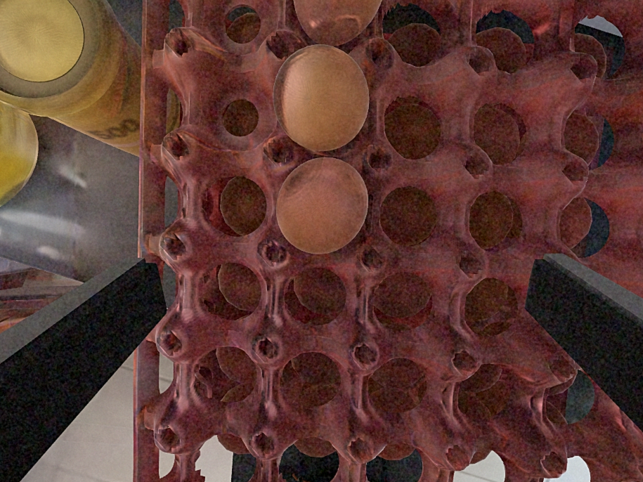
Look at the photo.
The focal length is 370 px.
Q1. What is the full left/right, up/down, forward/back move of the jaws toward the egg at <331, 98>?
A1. left 0.5 cm, up 4.1 cm and forward 9.1 cm

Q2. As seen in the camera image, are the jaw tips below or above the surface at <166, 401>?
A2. above

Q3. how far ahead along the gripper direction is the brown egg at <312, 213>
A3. 7.6 cm

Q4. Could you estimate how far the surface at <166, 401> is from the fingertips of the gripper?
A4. 16.4 cm

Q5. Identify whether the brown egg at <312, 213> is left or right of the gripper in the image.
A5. left

